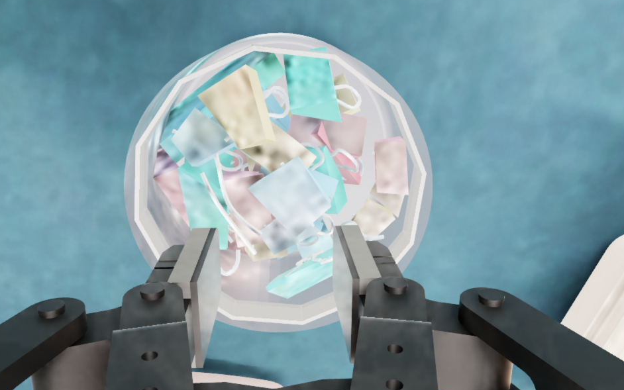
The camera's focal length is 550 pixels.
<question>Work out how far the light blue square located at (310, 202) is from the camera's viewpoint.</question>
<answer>18.6 cm</answer>
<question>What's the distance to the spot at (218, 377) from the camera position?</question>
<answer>26.4 cm</answer>
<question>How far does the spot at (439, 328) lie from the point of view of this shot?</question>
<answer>11.0 cm</answer>
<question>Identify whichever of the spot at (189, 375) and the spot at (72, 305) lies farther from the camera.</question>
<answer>The spot at (72, 305)</answer>
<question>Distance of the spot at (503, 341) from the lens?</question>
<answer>10.0 cm</answer>
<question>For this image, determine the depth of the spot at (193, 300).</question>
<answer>12.2 cm</answer>
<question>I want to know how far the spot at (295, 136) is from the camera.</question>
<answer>19.9 cm</answer>
